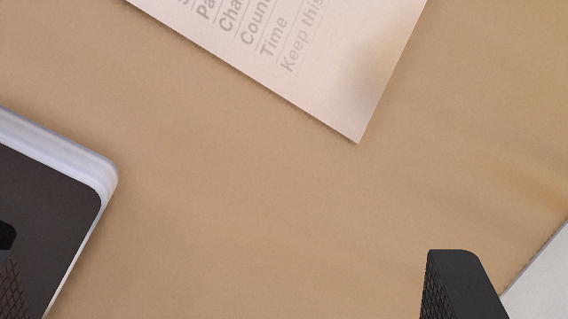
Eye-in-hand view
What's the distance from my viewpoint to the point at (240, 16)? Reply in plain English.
Roughly 15.9 centimeters.
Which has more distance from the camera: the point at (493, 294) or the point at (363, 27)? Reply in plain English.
The more distant is the point at (363, 27).
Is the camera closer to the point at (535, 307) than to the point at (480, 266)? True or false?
false
